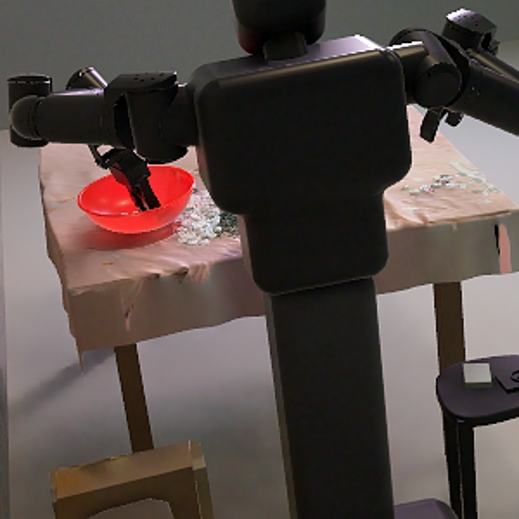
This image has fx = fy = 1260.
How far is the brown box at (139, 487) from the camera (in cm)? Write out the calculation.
Physical span ~ 27.1 cm
Endpoints: (57, 501), (195, 479)
Span in pixels = sqrt((195 - 57)**2 + (501 - 479)**2) = 140 px
Distance = focal length * physical span / span in pixels = 1260 * 27.1 / 140 = 243.9 cm
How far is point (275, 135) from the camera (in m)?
1.984
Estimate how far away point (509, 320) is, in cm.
353.2
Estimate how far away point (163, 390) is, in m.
3.471
